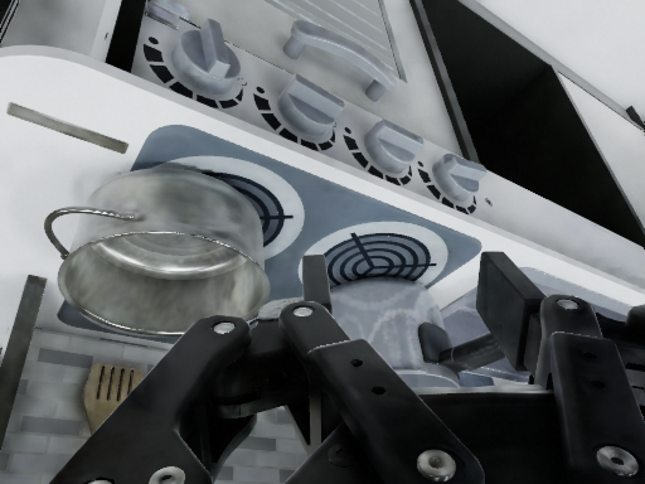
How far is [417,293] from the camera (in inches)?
16.28

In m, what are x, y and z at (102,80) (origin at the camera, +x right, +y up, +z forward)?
(-0.107, 0.078, 0.252)

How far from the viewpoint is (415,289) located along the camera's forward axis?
0.414 m

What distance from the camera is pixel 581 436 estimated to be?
3.02 inches

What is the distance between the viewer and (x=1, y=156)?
0.286 m

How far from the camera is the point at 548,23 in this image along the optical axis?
83.8 centimetres

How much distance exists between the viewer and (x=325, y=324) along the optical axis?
11.7 cm

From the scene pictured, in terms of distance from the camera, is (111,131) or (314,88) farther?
(314,88)

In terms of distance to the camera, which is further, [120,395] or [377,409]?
[120,395]

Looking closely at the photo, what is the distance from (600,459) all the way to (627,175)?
763 millimetres

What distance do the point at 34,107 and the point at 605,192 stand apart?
654 mm

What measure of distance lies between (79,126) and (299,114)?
0.129 meters

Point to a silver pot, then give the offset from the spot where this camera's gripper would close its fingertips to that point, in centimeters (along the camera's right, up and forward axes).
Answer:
(148,266), offset (-15.1, -0.6, 20.0)

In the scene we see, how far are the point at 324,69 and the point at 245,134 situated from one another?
151mm

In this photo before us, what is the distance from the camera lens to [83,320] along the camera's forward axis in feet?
1.448

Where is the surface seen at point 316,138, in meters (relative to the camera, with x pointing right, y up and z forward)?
(-0.004, 0.070, 0.349)

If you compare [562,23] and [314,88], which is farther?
[562,23]

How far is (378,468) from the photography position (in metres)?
0.077
